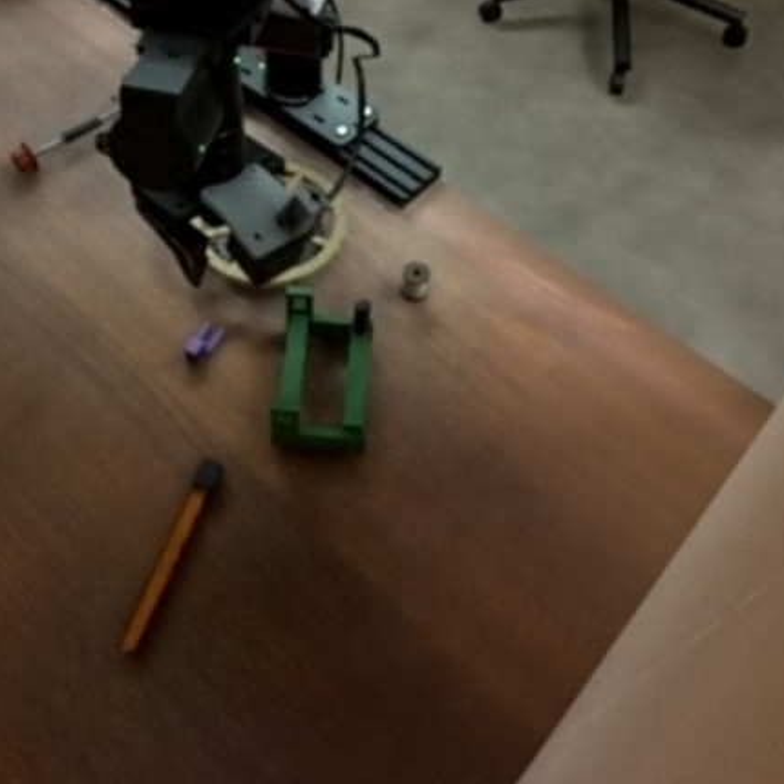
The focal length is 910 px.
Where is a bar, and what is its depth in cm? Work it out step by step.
Location: (170, 558)
Edges: (123, 648), (216, 460)
Size in the image = √((216 − 123)² + (648 − 460)²) = 210 px
Real size ≈ 15.8 cm
Distance from the camera = focal length × real size ÷ size in the image = 910 × 15.8 ÷ 210 = 68.5 cm
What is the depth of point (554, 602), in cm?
71.8
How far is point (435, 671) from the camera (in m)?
0.69
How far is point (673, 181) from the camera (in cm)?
196.7
